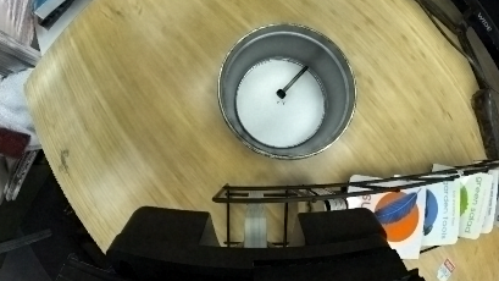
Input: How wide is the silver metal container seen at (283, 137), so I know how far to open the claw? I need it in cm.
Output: 11.5 cm
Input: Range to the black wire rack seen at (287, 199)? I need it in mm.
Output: 135 mm
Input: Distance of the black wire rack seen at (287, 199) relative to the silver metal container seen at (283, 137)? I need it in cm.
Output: 9.6 cm
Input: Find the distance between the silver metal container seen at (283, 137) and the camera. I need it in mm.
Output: 225 mm
